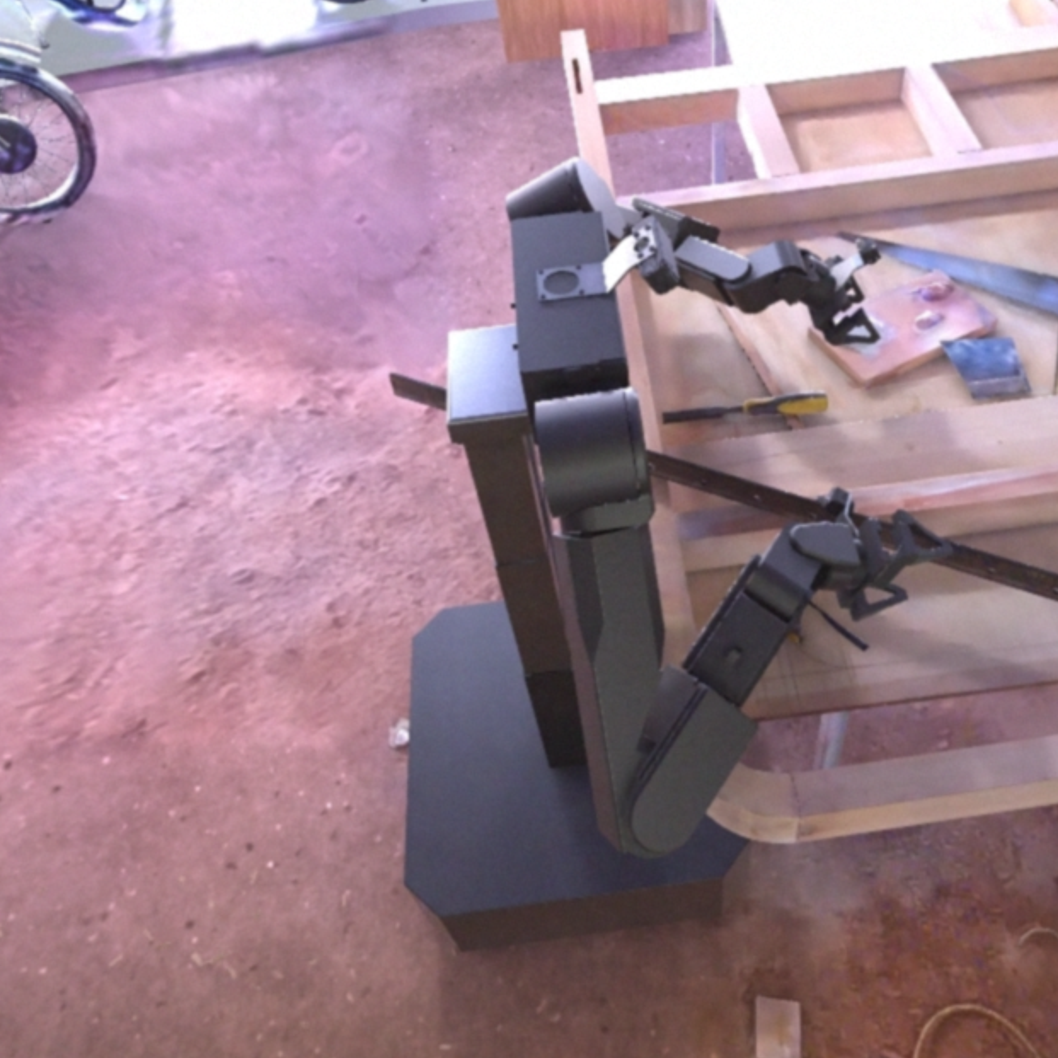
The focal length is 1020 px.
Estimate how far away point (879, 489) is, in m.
1.394
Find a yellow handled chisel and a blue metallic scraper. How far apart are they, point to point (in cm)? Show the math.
Yellow handled chisel: at (781, 402), depth ~ 156.4 cm
Blue metallic scraper: at (987, 380), depth ~ 160.1 cm
Difference in the image plane ~ 33.0 cm
Depth difference = 160.1 - 156.4 = 3.7 cm
Straight-line distance = sqrt(difference in the image plane**2 + depth difference**2) = sqrt(33.0**2 + 3.7**2) = 33.2 cm
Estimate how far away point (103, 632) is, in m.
2.418
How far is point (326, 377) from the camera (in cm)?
295.4
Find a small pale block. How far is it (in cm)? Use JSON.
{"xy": [769, 1040], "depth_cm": 175.0}
